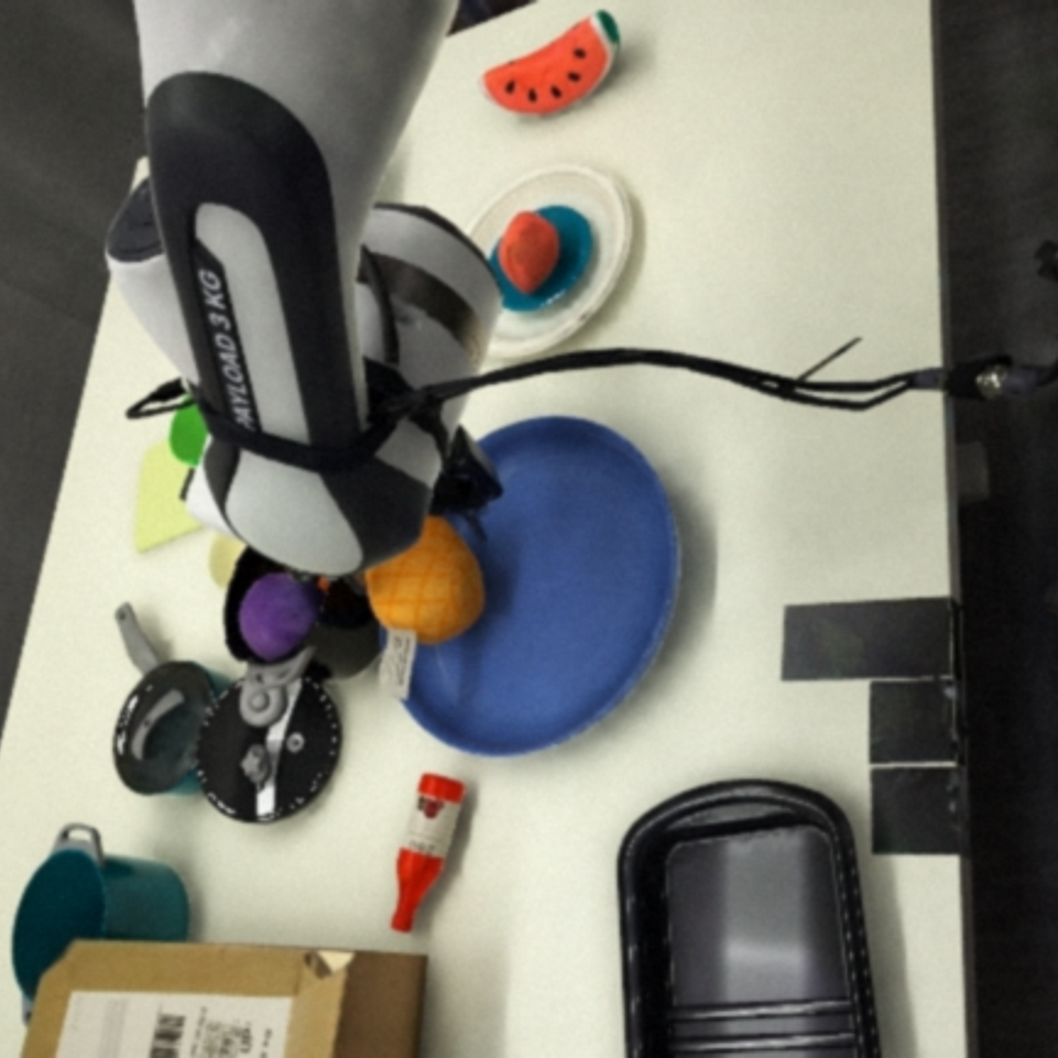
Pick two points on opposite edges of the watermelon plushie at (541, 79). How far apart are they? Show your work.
Physical size ≈ 12.3 cm
Edges: (497, 105), (619, 37)
Size in the image = √((619 − 497)² + (105 − 37)²) = 140 px
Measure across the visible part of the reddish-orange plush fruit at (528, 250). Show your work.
Physical size ≈ 5.7 cm
Edges: (512, 283), (545, 218)
Size in the image = √((545 − 512)² + (283 − 218)²) = 73 px
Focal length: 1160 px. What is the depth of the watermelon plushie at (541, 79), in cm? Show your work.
Distance from the camera = focal length × physical size / size in the image = 1160 × 12.3 / 140 = 101.9 cm
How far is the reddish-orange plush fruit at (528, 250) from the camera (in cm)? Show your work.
Distance from the camera = focal length × physical size / size in the image = 1160 × 5.7 / 73 = 90.6 cm
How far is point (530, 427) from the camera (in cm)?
86.4
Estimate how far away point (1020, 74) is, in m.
1.687
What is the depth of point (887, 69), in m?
0.847
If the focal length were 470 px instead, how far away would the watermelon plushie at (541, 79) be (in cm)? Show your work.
Distance from the camera = focal length × physical size / size in the image = 470 × 12.3 / 140 = 41.3 cm
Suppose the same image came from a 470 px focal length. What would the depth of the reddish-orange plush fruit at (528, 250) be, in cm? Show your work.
Distance from the camera = focal length × physical size / size in the image = 470 × 5.7 / 73 = 36.7 cm
